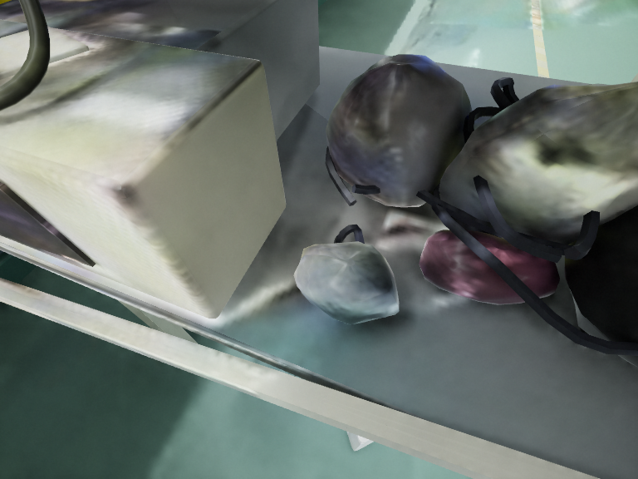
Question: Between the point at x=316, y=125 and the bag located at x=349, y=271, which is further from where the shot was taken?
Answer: The point at x=316, y=125

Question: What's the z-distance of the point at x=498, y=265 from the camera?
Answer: 18.1 centimetres

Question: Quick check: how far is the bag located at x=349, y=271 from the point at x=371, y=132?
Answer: 9.6 centimetres

